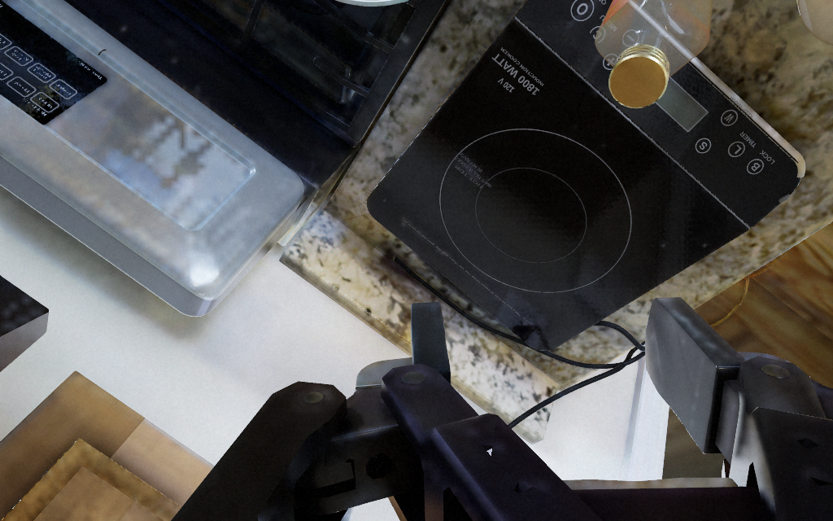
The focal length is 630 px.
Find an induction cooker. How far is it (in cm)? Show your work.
Position in the image: (532, 124)
Edge pixels: (463, 79), (691, 265)
Size in pixels = √((691 - 463)² + (265 - 79)²) = 294 px
True size ≈ 29.0 cm
Distance from the camera = focal length × true size / size in pixels = 630 × 29.0 / 294 = 62.1 cm
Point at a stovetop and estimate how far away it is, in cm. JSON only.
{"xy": [359, 124], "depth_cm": 72.0}
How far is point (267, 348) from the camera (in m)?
0.723
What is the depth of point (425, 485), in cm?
10.1
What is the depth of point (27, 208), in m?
0.677
